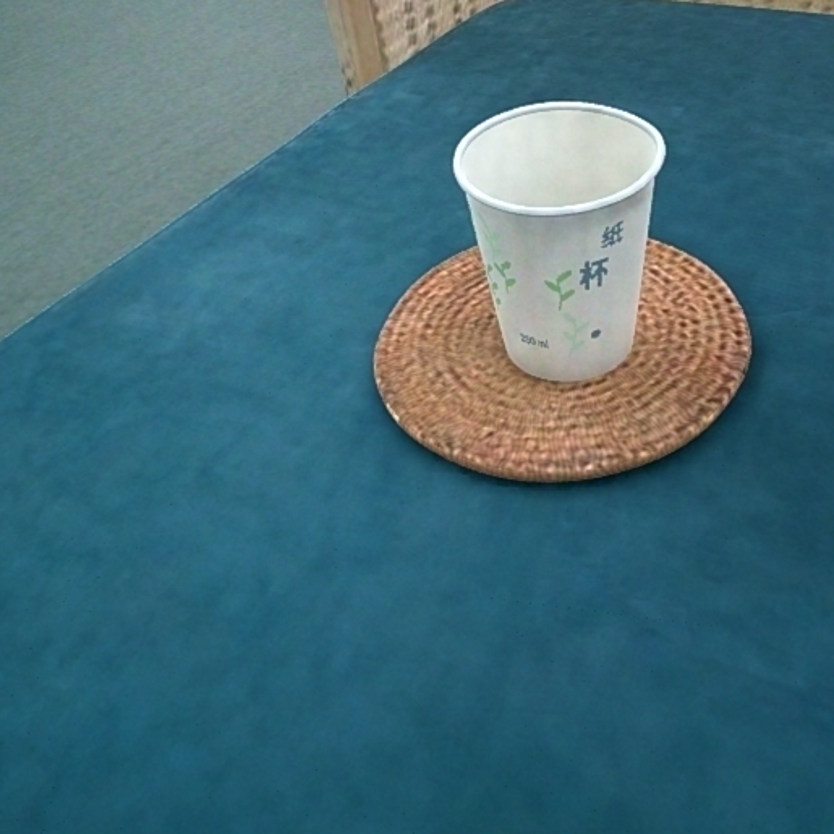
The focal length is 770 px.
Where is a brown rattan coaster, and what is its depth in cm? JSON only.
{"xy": [619, 418], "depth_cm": 28.5}
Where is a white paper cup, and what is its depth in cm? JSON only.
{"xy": [570, 302], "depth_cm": 26.7}
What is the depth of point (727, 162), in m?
0.417
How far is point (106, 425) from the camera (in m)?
0.323
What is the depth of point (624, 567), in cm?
25.0
